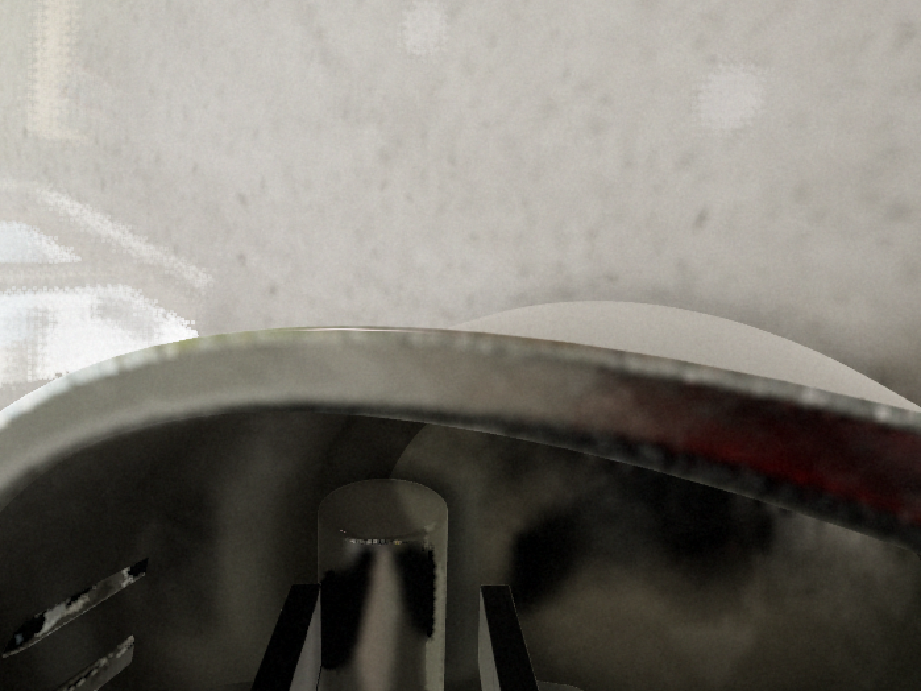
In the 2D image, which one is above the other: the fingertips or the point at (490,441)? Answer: The point at (490,441).
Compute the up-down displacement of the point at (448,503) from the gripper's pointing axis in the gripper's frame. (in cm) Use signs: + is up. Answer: 2.1
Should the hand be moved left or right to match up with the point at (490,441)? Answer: right
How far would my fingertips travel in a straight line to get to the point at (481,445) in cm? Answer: 4.5
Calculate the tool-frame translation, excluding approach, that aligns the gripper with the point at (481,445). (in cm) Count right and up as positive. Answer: [2.1, 3.9]
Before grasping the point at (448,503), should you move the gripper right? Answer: Yes.
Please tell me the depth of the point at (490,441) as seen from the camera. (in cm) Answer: 13.0
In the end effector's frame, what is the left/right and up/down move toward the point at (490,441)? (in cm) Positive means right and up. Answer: [2.3, 4.0]
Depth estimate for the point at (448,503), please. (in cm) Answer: 13.8
